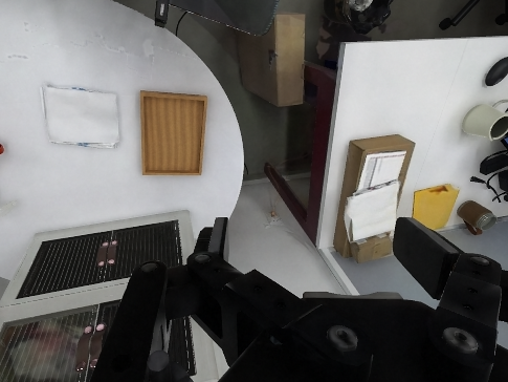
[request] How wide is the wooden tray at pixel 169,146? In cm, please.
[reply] I'd put it at 15.3 centimeters.
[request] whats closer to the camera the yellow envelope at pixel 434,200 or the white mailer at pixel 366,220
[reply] Closer: the white mailer
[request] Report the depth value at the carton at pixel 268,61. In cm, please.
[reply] Looks like 112.9 centimeters.
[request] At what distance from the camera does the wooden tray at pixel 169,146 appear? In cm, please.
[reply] It's 84.1 centimeters away.
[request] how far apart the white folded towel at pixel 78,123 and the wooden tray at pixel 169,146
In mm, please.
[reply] That's roughly 235 millimeters.
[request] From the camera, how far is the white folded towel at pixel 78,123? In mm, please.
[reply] Looks like 759 millimeters.
